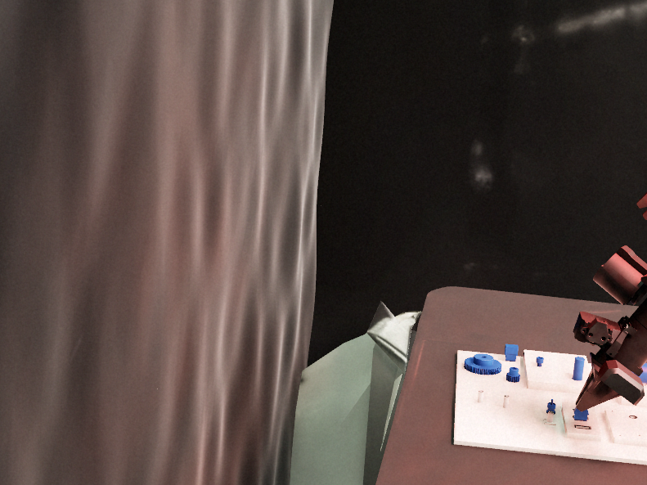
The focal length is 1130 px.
depth separation point (612, 423) to point (473, 327)	45 centimeters
point (432, 473)/point (378, 431) farther from lens	Point (378, 431)
point (568, 300) z-depth	232 centimeters
point (429, 410) camera distance	171 centimeters
camera depth of point (532, 450)	158 centimeters
real distance point (473, 327) to point (378, 431)	73 centimeters
